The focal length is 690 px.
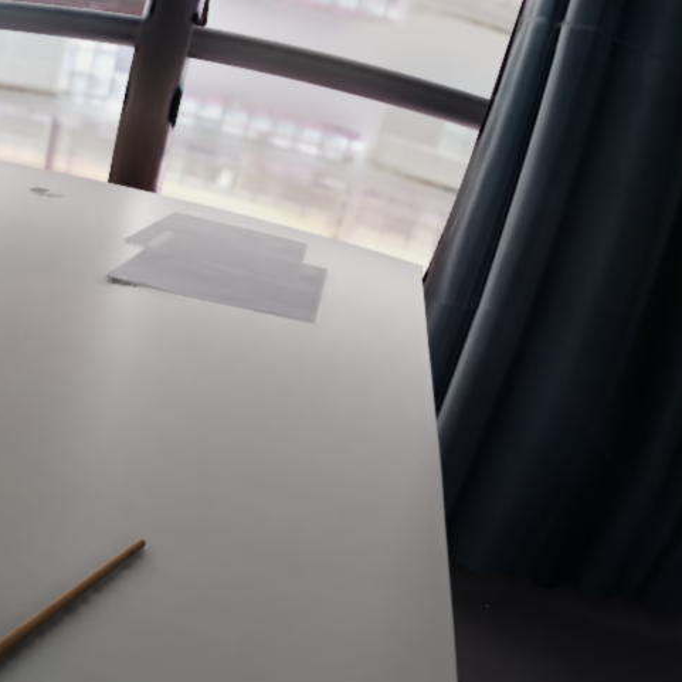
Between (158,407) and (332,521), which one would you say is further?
(158,407)

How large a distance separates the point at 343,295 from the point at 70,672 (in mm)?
557

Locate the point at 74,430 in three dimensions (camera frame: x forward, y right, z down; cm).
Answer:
(34.6, -14.2, 4.6)

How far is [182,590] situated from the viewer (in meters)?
0.259

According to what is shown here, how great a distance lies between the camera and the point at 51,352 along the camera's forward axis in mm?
422

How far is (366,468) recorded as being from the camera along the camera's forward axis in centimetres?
39.6

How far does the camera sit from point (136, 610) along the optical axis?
241 mm

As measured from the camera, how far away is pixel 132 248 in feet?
2.260

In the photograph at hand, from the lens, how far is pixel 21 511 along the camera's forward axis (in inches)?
10.73

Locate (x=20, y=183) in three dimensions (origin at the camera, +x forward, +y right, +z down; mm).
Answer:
(859, -437, -223)

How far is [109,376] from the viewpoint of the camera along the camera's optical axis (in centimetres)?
41.4

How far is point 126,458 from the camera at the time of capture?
1.102 feet

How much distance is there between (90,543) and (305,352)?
29.6 cm

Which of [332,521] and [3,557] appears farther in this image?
[332,521]

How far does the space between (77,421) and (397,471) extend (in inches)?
7.39

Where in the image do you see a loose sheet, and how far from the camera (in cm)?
(136, 268), 62.7 cm

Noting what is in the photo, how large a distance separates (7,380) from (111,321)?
13.2 centimetres
